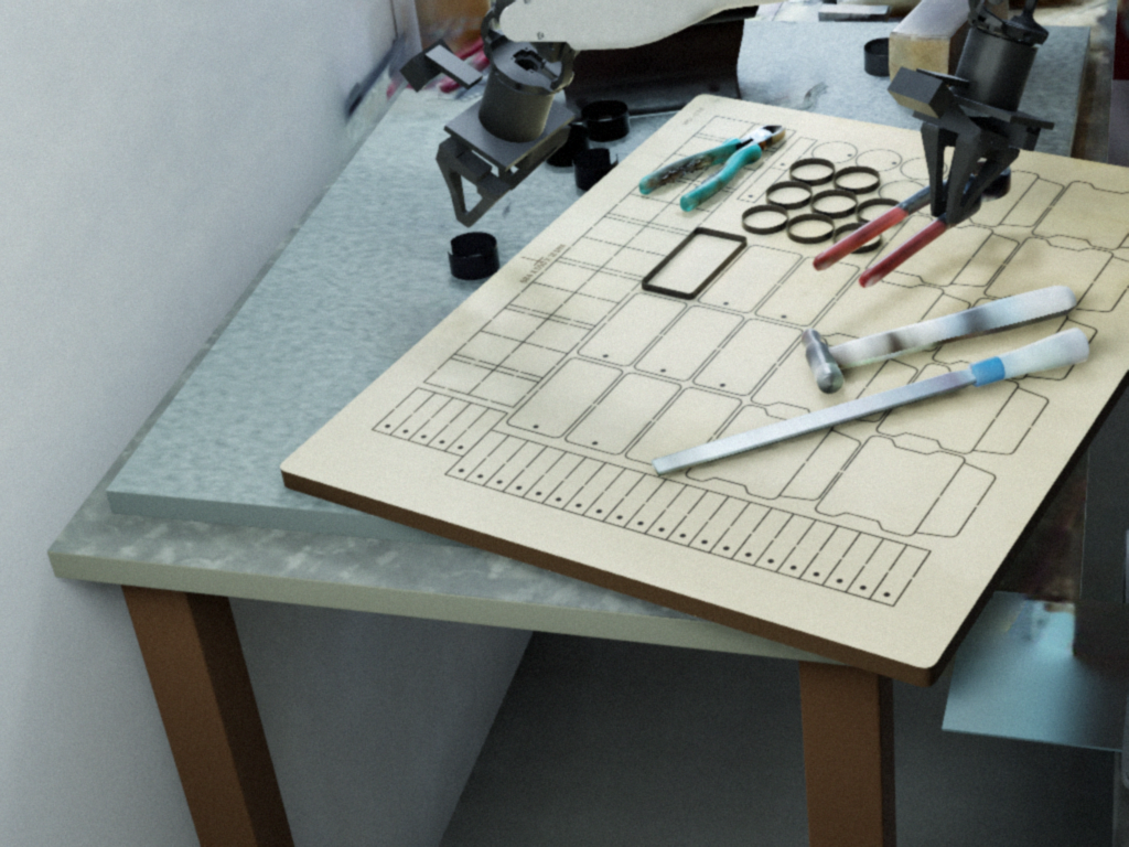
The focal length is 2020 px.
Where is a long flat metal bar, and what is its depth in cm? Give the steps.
Pixel: (1042, 357)
Endpoints: (652, 466), (1087, 342)
Size in the image = √((1087 − 652)² + (466 − 342)²) = 452 px
Actual size ≈ 35.5 cm
Distance = focal length × actual size / size in the image = 2020 × 35.5 / 452 = 158.7 cm
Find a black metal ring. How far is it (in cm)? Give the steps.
Pixel: (488, 264)
Endpoints: (449, 260), (498, 252)
Size in the image = √((498 − 449)² + (260 − 252)²) = 50 px
Actual size ≈ 4.5 cm
Distance = focal length × actual size / size in the image = 2020 × 4.5 / 50 = 181.8 cm
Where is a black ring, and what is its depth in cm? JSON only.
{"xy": [599, 109], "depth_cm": 204.7}
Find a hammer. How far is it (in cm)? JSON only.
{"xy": [1033, 312], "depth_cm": 162.2}
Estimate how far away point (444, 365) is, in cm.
168.3
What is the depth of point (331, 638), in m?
2.169
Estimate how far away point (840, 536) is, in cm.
144.4
